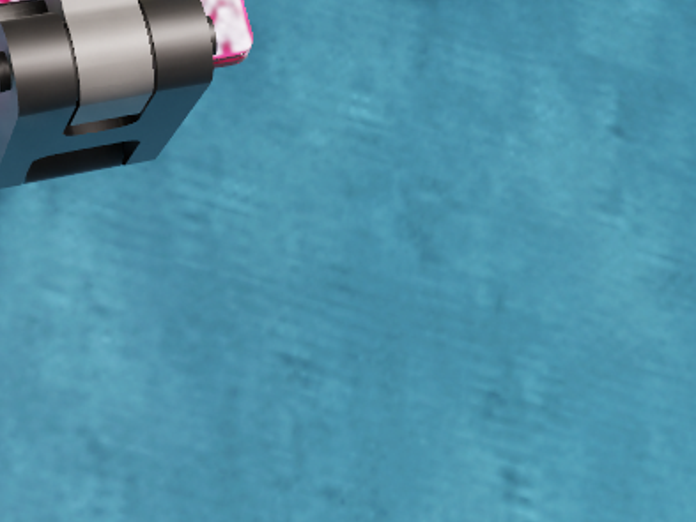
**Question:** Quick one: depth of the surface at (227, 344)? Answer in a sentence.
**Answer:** In camera coordinates, the surface at (227, 344) has a depth of 37.7 centimetres.

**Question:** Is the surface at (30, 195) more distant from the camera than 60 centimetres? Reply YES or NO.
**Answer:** NO

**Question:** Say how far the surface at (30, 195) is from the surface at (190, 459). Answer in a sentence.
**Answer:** The segment joining the surface at (30, 195) and the surface at (190, 459) has a length of 5.5 centimetres.

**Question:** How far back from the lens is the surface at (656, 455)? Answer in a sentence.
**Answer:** The surface at (656, 455) appears at a camera distance of 38.7 centimetres.

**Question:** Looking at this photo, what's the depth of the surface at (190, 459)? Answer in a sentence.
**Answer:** The surface at (190, 459) lies at roughly 36.9 centimetres from the camera.

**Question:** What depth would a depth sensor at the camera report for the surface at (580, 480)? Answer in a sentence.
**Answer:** The distance between the lens and the surface at (580, 480) is 38.3 centimetres.

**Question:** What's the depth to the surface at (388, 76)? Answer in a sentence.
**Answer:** The camera is separated from the surface at (388, 76) by 39.9 centimetres.

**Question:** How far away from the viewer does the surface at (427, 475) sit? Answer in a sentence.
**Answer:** In camera coordinates, the surface at (427, 475) has a depth of 37.7 centimetres.

